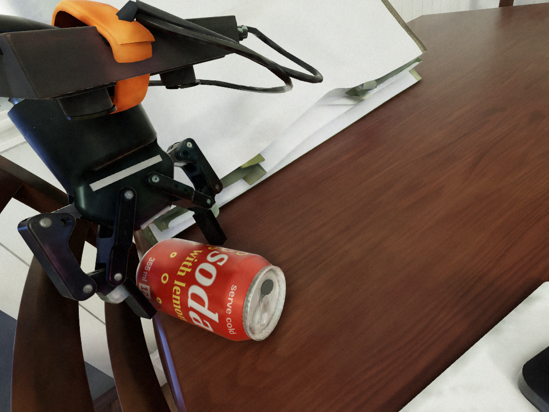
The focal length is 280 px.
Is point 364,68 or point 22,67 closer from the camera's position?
point 22,67

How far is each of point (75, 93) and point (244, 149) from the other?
25.7 cm

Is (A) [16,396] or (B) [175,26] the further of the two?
(A) [16,396]

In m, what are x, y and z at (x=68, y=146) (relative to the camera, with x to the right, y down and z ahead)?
(-0.125, -0.036, 0.171)

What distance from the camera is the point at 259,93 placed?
0.379 metres

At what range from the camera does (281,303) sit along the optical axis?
234 millimetres

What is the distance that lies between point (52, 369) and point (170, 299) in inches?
3.75

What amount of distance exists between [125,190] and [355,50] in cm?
41.5

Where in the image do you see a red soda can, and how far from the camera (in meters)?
[189, 290], 0.208 meters

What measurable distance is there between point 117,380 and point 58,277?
166mm

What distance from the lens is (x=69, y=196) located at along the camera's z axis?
0.193 m

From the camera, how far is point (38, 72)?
0.334ft

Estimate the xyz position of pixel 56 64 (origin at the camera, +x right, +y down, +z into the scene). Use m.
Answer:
(-0.082, -0.053, 0.106)

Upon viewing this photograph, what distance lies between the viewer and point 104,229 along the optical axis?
0.703 feet

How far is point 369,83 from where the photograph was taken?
41.7cm

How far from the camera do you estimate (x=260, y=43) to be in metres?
0.422

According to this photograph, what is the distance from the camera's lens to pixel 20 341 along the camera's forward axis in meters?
0.223

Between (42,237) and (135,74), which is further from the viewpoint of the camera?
(42,237)
